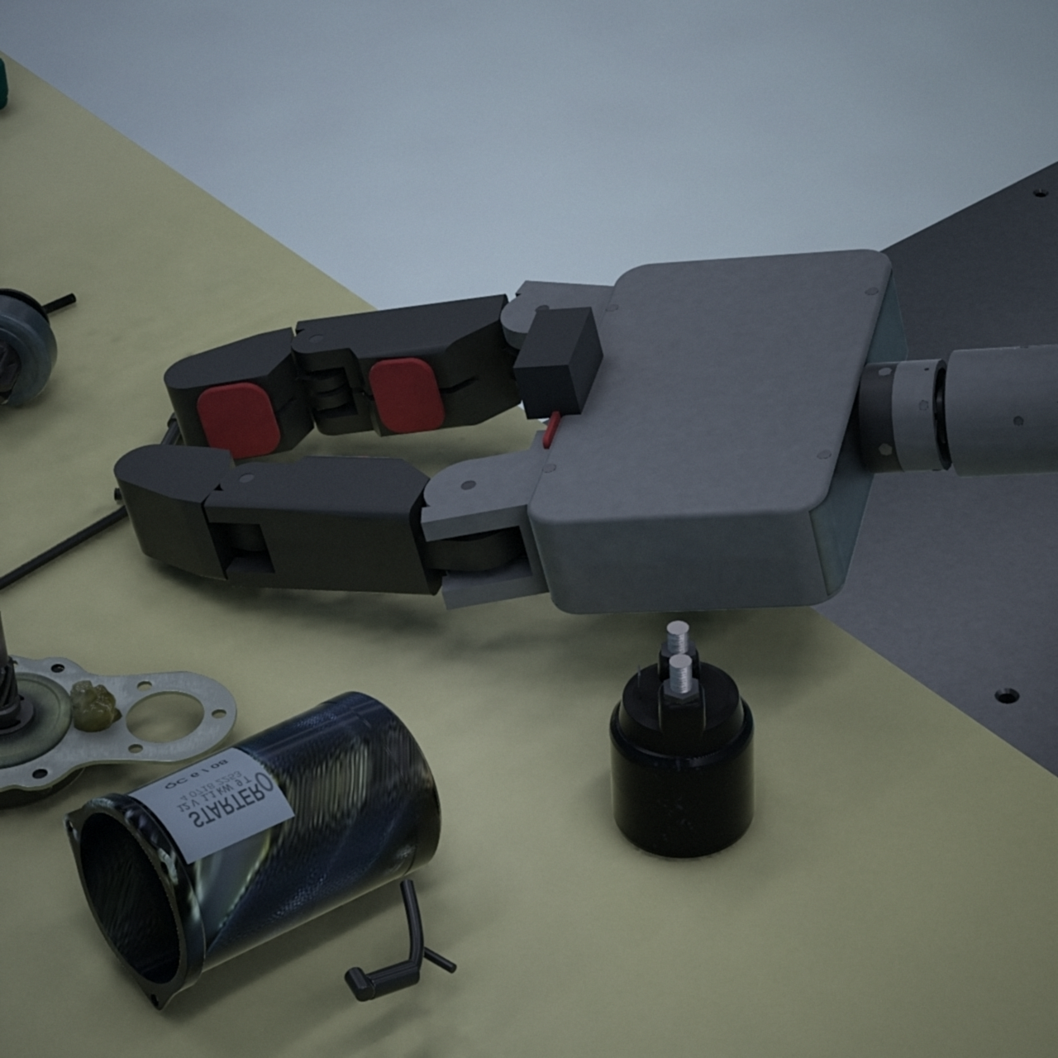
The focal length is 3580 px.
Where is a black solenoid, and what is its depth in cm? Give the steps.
Position in the image: (697, 810)
Edges: (680, 621), (683, 858)
Apparent size = √((683 − 680)² + (858 − 621)²) = 237 px
True size ≈ 8.6 cm
Distance from the camera = focal length × true size / apparent size = 3580 × 8.6 / 237 = 129.9 cm
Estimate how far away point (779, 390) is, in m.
1.345
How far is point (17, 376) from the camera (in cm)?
151.3
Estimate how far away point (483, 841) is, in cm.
129.6
